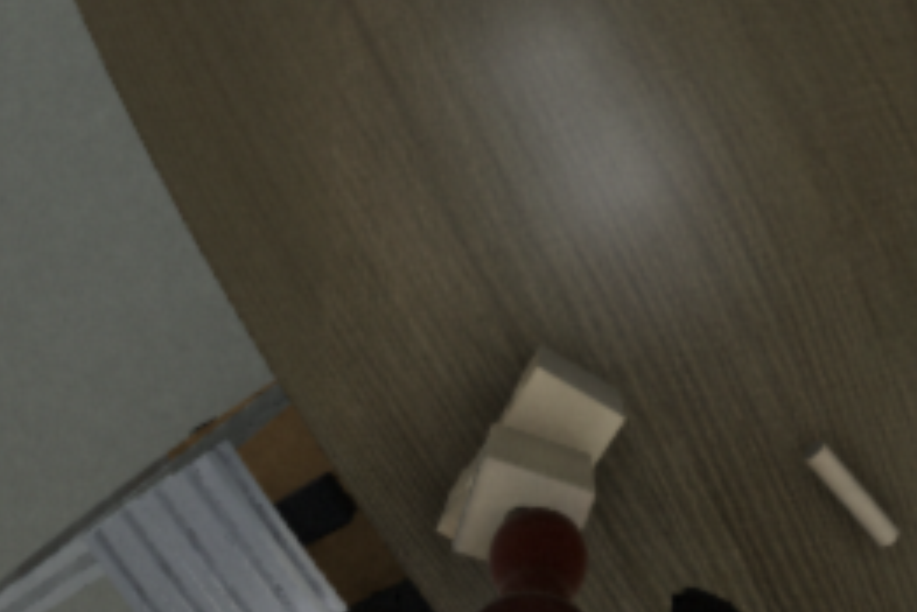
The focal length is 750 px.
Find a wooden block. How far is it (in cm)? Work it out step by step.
Location: (554, 393)
Edges: (518, 382), (615, 434)
Size in pixels = sqrt((615 - 518)^2 + (434 - 382)^2) = 110 px
True size: about 3.1 cm
Depth = focal length * true size / size in pixels = 750 * 3.1 / 110 = 21.1 cm
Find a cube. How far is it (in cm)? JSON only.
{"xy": [526, 477], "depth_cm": 18.4}
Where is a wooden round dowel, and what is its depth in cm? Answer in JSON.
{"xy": [873, 522], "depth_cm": 24.3}
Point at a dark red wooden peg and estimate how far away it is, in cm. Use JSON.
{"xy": [544, 571], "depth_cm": 16.2}
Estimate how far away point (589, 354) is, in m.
0.237
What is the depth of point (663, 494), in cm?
24.9
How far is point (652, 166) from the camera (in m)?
0.222
